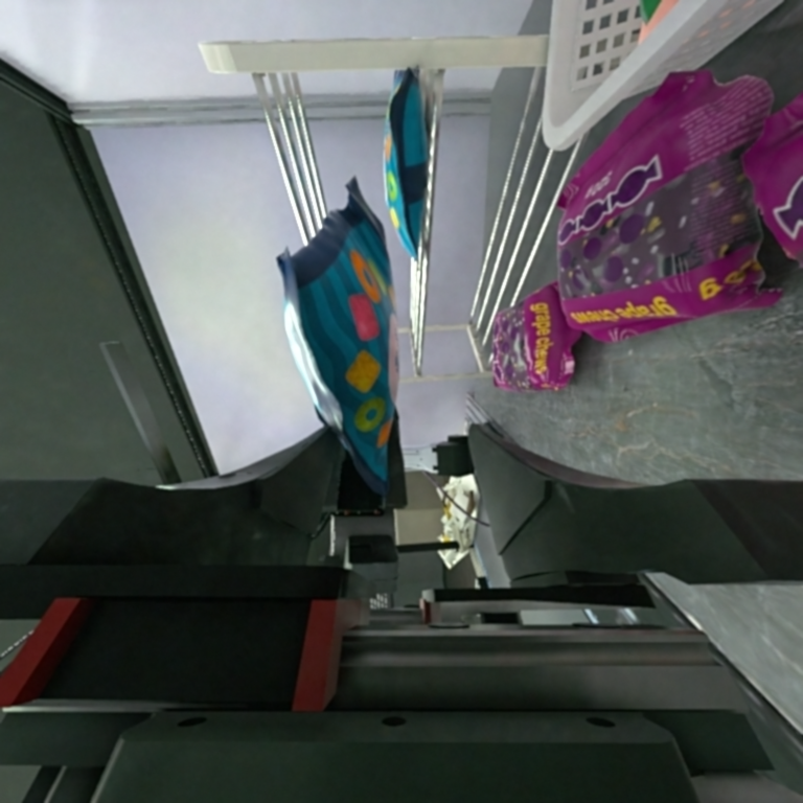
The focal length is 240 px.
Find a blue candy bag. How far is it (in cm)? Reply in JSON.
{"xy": [407, 216], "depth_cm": 29.9}
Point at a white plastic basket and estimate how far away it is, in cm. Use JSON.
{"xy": [567, 110], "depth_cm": 20.7}
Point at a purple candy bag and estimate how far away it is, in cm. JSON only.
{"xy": [624, 266], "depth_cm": 18.2}
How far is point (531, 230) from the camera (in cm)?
40.7
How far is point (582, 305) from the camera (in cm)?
22.9
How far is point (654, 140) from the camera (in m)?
0.153
